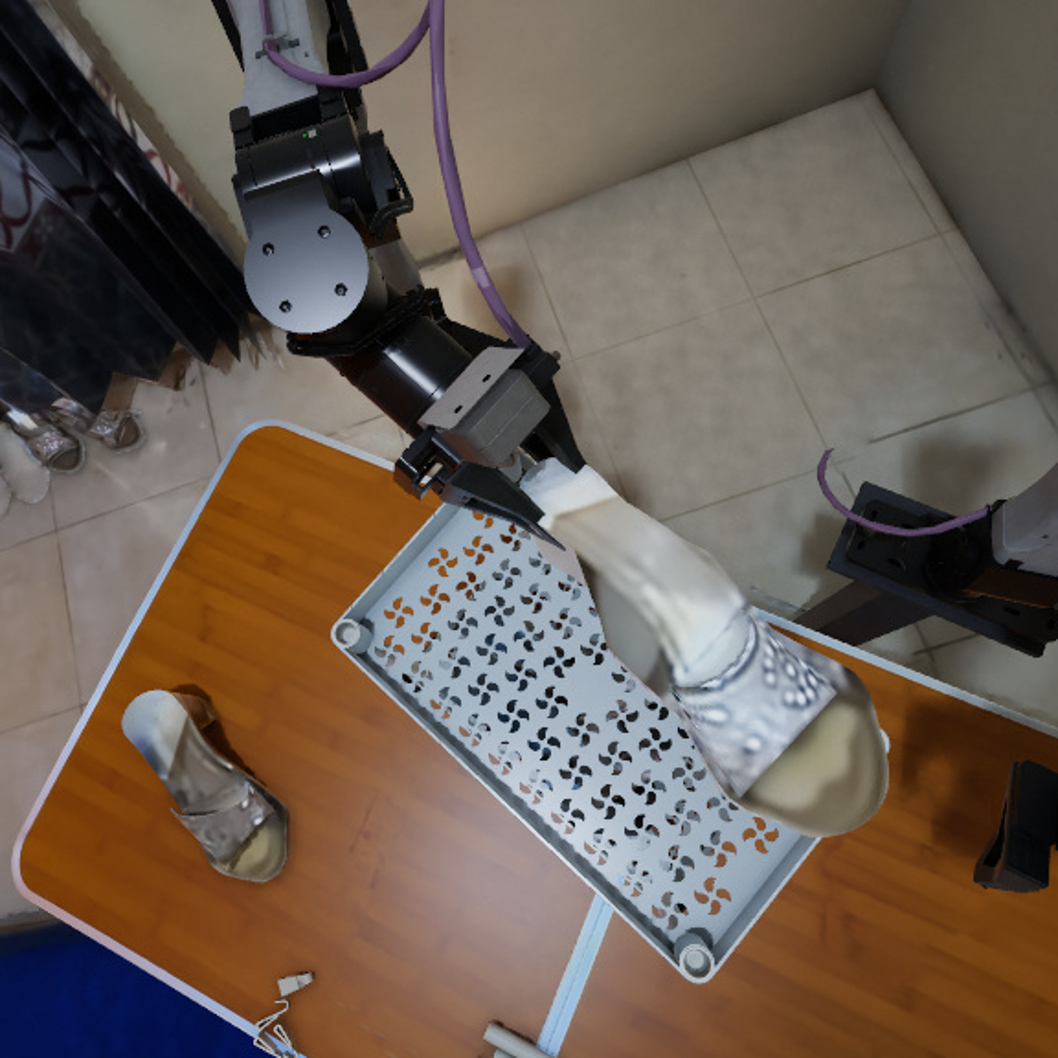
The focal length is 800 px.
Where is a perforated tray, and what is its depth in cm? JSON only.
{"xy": [579, 686], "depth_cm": 56.1}
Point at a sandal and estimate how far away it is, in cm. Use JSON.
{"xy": [695, 634], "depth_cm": 43.9}
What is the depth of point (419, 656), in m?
0.583
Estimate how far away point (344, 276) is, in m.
0.358
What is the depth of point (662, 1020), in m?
0.754
